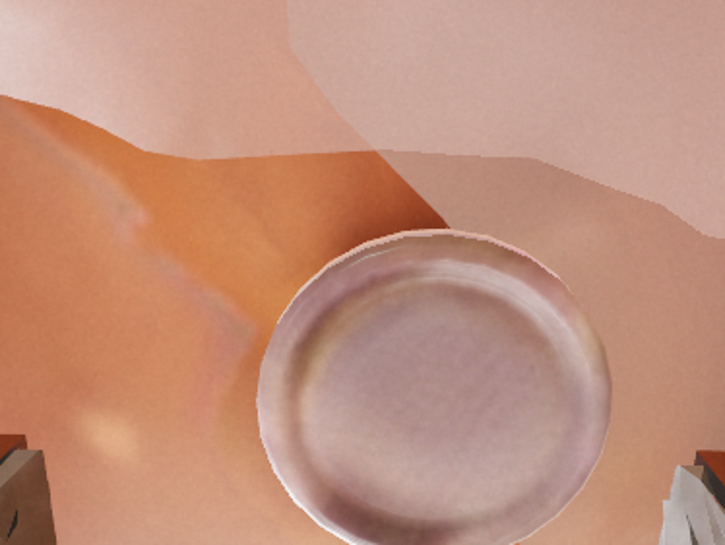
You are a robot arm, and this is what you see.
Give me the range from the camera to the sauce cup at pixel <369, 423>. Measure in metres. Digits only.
0.094
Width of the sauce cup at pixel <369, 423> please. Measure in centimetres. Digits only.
4.1
